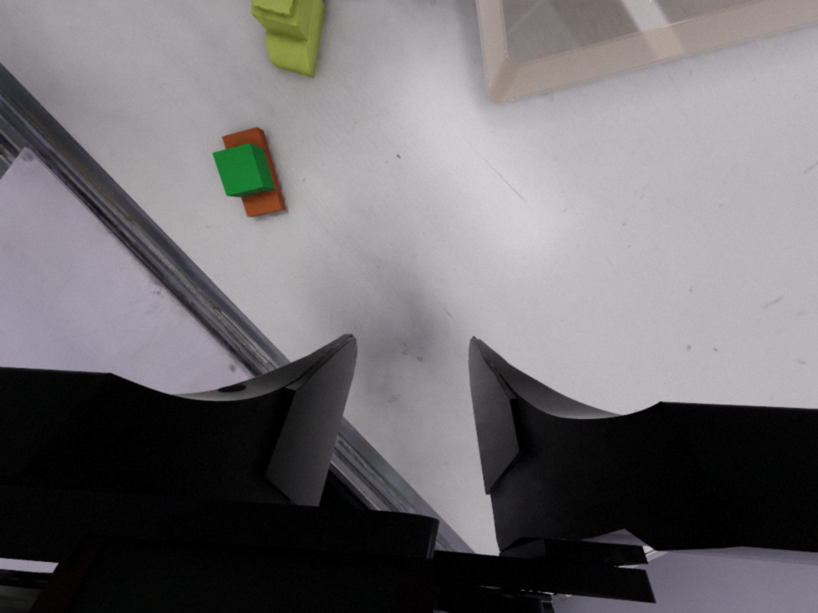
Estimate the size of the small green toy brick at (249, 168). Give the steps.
True span ≈ 3.7 cm
Opposite edges: (220, 177), (268, 164)
Apparent span = √((268 - 220)² + (177 - 164)²) = 50 px
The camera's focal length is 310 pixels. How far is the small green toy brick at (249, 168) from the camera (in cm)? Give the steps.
Distance = focal length × true span / apparent span = 310 × 3.7 / 50 = 22.9 cm
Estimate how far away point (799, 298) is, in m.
0.257
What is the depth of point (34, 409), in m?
0.033
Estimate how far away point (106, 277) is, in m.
0.306
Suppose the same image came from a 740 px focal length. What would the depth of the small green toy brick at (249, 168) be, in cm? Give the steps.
Distance = focal length × true span / apparent span = 740 × 3.7 / 50 = 54.8 cm
